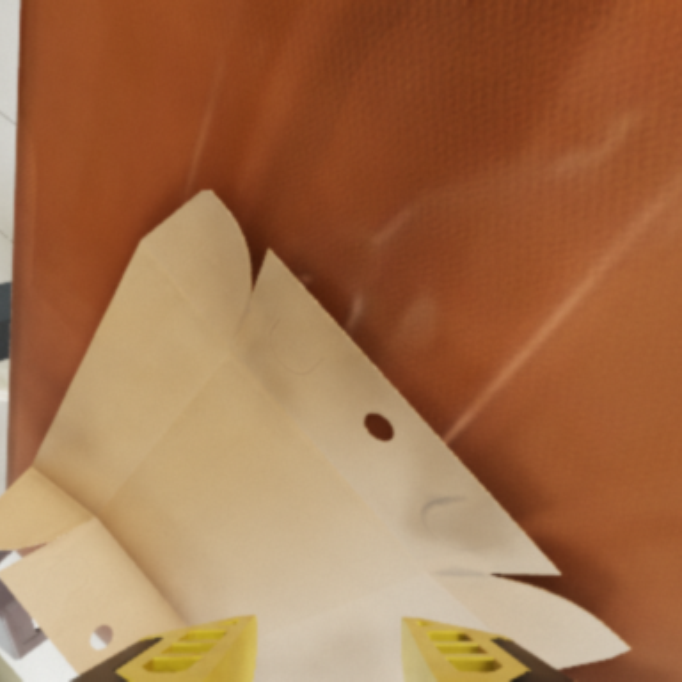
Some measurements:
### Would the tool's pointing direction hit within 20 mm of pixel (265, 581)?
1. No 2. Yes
1.

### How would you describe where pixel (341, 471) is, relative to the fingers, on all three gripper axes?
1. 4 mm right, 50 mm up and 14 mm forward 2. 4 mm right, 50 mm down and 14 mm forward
1.

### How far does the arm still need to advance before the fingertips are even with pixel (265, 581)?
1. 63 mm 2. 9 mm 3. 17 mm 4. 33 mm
1.

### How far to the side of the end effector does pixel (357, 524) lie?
10 mm right

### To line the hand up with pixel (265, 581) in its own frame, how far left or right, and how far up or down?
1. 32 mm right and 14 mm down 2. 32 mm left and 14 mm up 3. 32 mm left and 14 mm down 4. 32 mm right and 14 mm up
3.

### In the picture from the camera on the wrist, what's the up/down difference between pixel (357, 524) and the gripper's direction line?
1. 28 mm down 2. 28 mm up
2.

